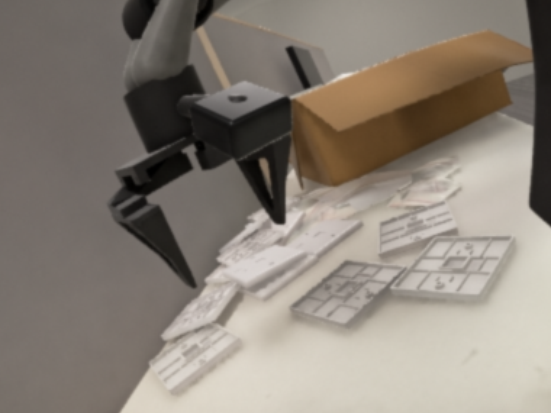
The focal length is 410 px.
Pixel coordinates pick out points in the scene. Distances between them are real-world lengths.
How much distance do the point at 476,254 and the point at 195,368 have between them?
0.951 feet

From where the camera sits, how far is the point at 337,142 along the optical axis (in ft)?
2.530

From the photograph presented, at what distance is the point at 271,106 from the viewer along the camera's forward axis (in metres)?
0.206

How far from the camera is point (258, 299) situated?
18.52 inches

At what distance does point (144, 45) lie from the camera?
0.249 m

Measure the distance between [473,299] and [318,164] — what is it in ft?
1.864

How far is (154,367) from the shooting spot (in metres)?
0.419

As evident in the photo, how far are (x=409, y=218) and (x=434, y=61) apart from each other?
394 millimetres

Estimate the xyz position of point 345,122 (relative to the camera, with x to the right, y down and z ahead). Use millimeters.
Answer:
(111, -135, 637)

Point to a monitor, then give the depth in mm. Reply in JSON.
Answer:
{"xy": [309, 80], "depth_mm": 1587}

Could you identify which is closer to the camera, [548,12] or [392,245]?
[548,12]

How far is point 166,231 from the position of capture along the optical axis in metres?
0.259

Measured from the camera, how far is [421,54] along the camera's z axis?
0.737m

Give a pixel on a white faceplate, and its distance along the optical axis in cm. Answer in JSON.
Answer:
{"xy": [474, 271], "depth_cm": 30.5}

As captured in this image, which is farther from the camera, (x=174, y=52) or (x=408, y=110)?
(x=408, y=110)

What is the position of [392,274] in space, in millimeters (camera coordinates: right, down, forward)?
(111, 65, 374)

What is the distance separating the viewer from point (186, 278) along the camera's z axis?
286 millimetres

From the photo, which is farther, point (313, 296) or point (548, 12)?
point (313, 296)

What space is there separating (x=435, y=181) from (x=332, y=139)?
268mm

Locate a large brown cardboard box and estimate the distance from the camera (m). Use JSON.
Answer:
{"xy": [411, 97], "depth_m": 0.641}
